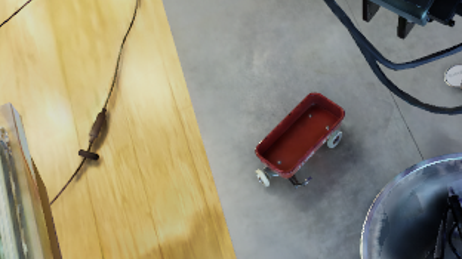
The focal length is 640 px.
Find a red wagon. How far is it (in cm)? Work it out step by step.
Position in the image: (302, 135)
Edges: (262, 184), (339, 106)
Size in pixels = √((339 − 262)² + (184 − 106)²) = 110 px
Actual size ≈ 11.7 cm
Distance = focal length × actual size / size in pixels = 640 × 11.7 / 110 = 68.1 cm
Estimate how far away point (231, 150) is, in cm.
72.8
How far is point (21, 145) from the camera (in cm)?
75.0
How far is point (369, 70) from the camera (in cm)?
75.0
